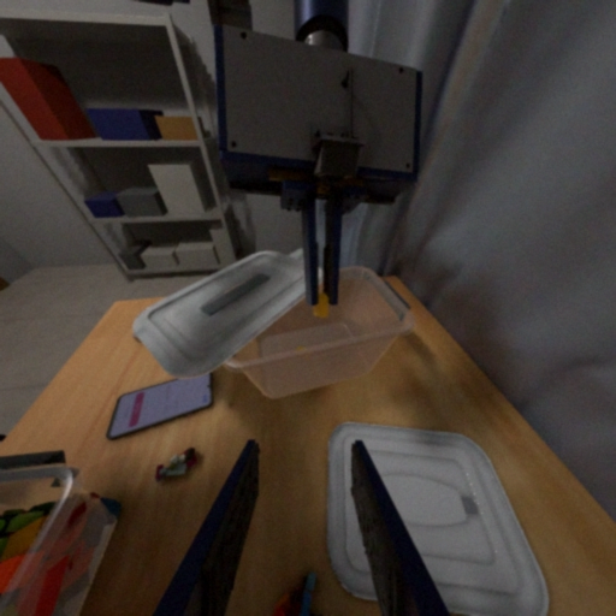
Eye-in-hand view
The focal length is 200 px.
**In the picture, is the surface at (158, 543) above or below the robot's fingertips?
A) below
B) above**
A)

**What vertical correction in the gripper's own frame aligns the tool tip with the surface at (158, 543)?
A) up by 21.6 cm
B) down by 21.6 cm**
B)

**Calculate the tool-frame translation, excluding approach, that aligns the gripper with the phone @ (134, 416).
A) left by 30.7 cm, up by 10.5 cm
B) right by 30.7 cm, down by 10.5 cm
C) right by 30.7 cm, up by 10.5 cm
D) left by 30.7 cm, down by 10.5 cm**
D)

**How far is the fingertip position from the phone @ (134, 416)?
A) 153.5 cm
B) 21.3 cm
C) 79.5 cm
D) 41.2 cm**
D)

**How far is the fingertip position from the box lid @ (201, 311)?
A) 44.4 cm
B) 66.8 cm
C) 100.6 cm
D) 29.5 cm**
D)

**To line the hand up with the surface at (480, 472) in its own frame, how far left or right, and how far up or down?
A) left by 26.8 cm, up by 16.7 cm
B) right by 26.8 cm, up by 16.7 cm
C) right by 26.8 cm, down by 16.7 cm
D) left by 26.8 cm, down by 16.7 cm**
C)

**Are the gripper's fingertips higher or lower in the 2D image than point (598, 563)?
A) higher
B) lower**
A)

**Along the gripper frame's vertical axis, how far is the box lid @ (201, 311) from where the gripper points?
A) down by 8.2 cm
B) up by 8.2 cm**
B)

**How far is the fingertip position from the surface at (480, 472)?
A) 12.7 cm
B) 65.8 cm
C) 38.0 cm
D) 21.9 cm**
C)

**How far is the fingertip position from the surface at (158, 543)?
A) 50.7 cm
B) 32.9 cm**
B)

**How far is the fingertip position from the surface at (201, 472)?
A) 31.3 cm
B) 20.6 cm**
A)

